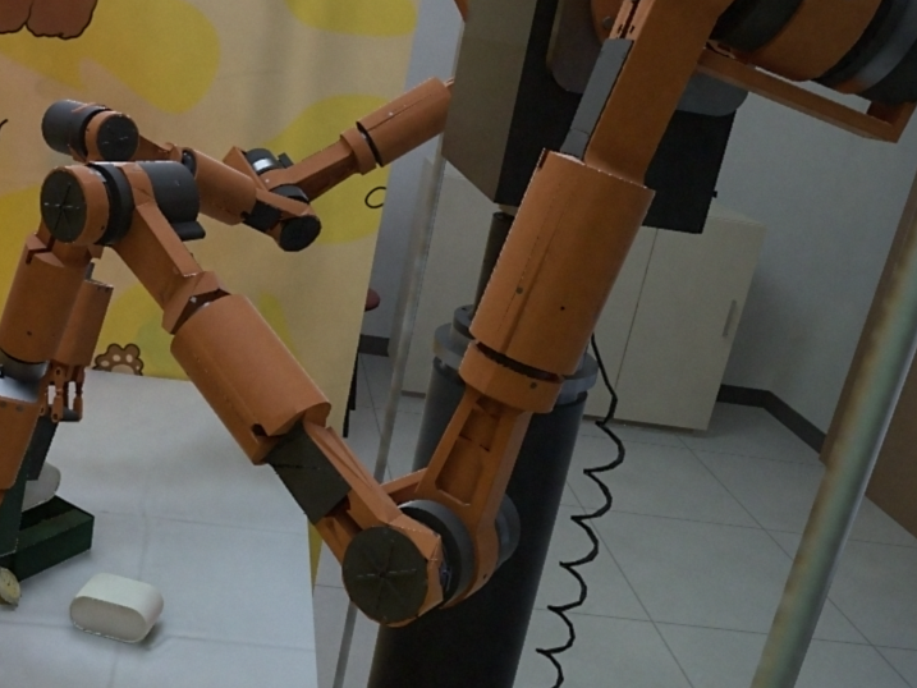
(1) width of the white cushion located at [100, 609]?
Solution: 75 mm.
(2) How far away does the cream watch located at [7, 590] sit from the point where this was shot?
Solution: 907 mm.
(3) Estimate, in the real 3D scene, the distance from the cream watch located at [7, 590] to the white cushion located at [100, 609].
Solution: 92 mm.
